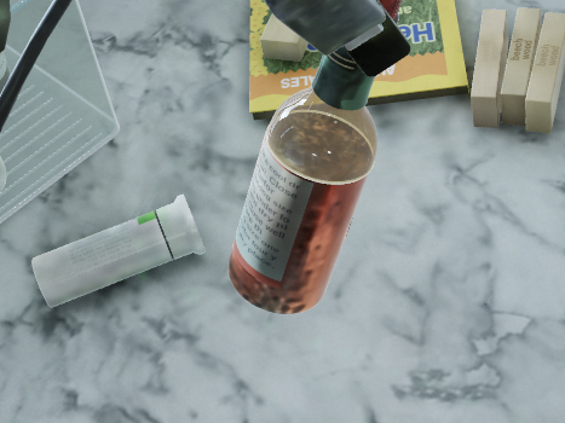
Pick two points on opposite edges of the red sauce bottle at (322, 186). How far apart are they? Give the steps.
Physical size ≈ 4.9 cm
Edge pixels: (256, 161), (359, 200)
Size in pixels = √((359 - 256)² + (200 - 161)²) = 110 px
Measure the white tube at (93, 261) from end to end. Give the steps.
Physical size ≈ 7.0 cm
Edge pixels: (38, 284), (164, 234)
Size in pixels = √((164 - 38)² + (284 - 234)²) = 136 px
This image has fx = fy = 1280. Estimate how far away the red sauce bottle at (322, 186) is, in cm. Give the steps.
Distance from the camera = focal length × physical size / size in pixels = 1280 × 4.9 / 110 = 57.0 cm
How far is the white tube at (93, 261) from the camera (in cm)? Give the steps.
Distance from the camera = focal length × physical size / size in pixels = 1280 × 7.0 / 136 = 65.9 cm
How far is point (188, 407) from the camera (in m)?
0.636
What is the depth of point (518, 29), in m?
0.756
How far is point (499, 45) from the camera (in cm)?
74.9
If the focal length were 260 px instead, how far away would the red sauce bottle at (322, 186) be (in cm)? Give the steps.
Distance from the camera = focal length × physical size / size in pixels = 260 × 4.9 / 110 = 11.6 cm
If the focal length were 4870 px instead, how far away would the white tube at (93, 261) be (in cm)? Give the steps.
Distance from the camera = focal length × physical size / size in pixels = 4870 × 7.0 / 136 = 250.7 cm
